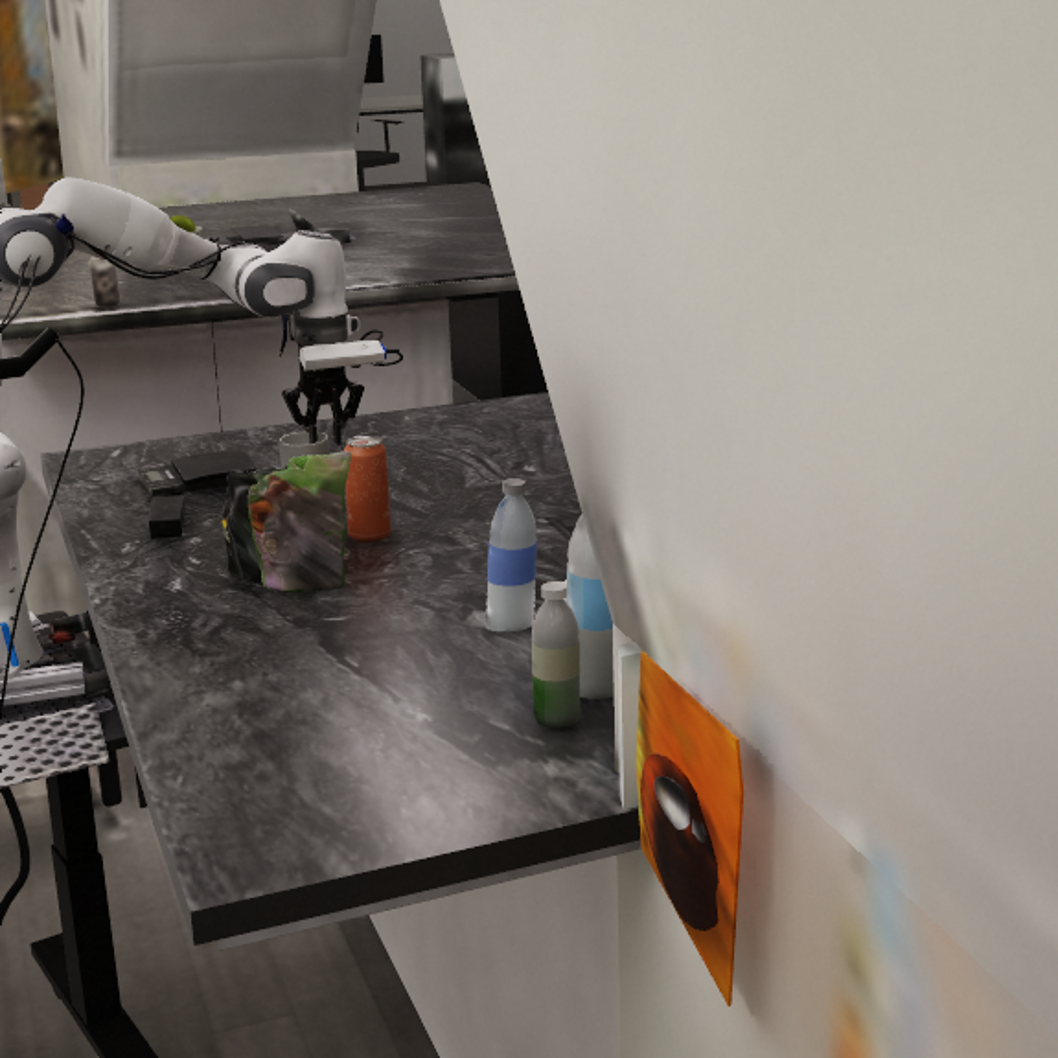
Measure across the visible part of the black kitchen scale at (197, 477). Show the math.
Actual size ≈ 19.0 cm
Edges: (141, 481), (253, 463)
Apparent size = √((253 − 141)² + (481 − 463)²) = 113 px
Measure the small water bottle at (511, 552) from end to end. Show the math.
Actual size ≈ 21.3 cm
Edges: (509, 632), (514, 478)
Apparent size = √((514 − 509)² + (632 − 478)²) = 154 px
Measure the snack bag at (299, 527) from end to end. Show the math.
Actual size ≈ 19.5 cm
Edges: (299, 456), (299, 592)
Apparent size = 592 − 456 = 136 px
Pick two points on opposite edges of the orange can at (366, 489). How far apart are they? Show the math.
Actual size ≈ 16.4 cm
Edges: (363, 436), (370, 542)
Apparent size = √((370 − 363)² + (542 − 436)²) = 106 px
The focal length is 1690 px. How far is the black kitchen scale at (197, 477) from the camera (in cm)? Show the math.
Depth = focal length × actual size ÷ apparent size = 1690 × 19.0 ÷ 113 = 284.2 cm
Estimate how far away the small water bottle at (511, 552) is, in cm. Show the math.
Depth = focal length × actual size ÷ apparent size = 1690 × 21.3 ÷ 154 = 233.7 cm
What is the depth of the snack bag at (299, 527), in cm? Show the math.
Depth = focal length × actual size ÷ apparent size = 1690 × 19.5 ÷ 136 = 242.3 cm
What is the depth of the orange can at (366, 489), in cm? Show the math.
Depth = focal length × actual size ÷ apparent size = 1690 × 16.4 ÷ 106 = 261.5 cm
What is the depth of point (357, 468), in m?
2.571
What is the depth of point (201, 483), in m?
2.871
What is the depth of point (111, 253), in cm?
255.2
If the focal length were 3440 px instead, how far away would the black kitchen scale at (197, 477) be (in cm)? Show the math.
Depth = focal length × actual size ÷ apparent size = 3440 × 19.0 ÷ 113 = 578.4 cm
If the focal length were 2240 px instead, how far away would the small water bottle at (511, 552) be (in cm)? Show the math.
Depth = focal length × actual size ÷ apparent size = 2240 × 21.3 ÷ 154 = 309.8 cm
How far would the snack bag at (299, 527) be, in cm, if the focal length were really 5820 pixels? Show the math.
Depth = focal length × actual size ÷ apparent size = 5820 × 19.5 ÷ 136 = 834.5 cm
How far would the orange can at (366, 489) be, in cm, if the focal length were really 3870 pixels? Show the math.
Depth = focal length × actual size ÷ apparent size = 3870 × 16.4 ÷ 106 = 598.8 cm
